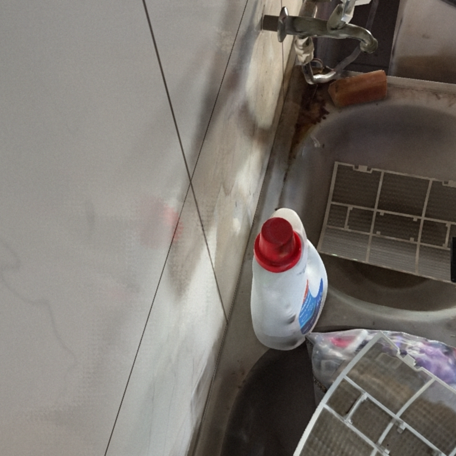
Would you mind estimating how wide the orange soap bar is (centimeters)? Tell me briefly. Answer: About 6 centimetres.
Measure the orange soap bar for me, longest side. (in centimeters) Tell me briefly. Answer: 11 centimetres or so.
Estimate the true distance between the white detergent bottle seen at column 279, row 306 and the orange soap bar seen at column 339, row 93. (in centimeters) Tell me briefly. Answer: Estimated: 55 centimetres.
Of the wall tap seen at column 332, row 29 and the orange soap bar, which one is farther from the camera? Tell me briefly. Answer: The orange soap bar, I'd say.
Distance, the wall tap seen at column 332, row 29 to the filter seen at column 369, row 209 (centimeters)? Tell me briefly. Answer: approx 52 centimetres
